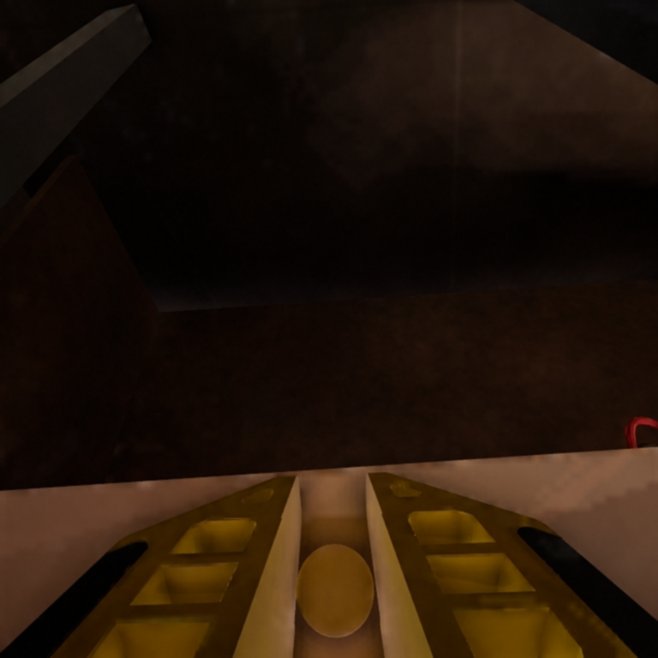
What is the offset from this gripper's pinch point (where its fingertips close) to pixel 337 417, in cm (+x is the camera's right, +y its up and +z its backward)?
(1.6, -13.0, -66.1)

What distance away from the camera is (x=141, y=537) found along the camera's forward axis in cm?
6.4

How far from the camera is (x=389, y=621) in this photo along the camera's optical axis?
0.07m

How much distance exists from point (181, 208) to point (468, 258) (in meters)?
0.61

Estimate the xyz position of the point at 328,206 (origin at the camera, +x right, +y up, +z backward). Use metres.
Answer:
(-0.001, 0.237, -0.770)

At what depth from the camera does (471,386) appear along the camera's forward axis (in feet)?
2.58

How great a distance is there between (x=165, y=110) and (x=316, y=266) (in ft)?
1.31

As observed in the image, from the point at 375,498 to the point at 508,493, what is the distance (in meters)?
0.04

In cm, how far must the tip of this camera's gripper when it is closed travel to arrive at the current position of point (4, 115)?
36.3

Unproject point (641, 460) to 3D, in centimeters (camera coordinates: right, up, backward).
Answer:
(7.9, -3.3, -10.1)

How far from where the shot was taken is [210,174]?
2.327 ft

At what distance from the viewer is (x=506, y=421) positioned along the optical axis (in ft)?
2.41

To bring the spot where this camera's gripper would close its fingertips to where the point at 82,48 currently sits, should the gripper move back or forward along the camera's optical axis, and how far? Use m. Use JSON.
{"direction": "forward", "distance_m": 0.301}

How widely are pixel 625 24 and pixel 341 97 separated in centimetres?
45.2

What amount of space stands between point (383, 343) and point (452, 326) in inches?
6.49

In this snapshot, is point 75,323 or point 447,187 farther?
point 447,187

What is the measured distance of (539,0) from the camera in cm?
33.5

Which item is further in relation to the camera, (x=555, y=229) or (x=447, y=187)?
(x=555, y=229)

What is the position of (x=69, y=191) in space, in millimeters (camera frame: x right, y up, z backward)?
(-423, 225, -649)

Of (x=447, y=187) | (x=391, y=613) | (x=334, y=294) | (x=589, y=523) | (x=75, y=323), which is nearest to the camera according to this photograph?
(x=391, y=613)

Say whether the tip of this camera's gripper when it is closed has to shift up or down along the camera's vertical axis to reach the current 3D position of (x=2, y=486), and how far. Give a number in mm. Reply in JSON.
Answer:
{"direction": "down", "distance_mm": 152}

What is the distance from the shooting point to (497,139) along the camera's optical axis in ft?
2.26

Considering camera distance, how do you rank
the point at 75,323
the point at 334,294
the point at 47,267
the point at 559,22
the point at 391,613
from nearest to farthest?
the point at 391,613
the point at 559,22
the point at 47,267
the point at 75,323
the point at 334,294

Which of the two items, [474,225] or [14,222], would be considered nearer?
[14,222]

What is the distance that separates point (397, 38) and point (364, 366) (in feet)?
1.83

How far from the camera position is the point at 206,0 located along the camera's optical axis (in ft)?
1.74

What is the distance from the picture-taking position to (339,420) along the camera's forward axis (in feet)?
2.46
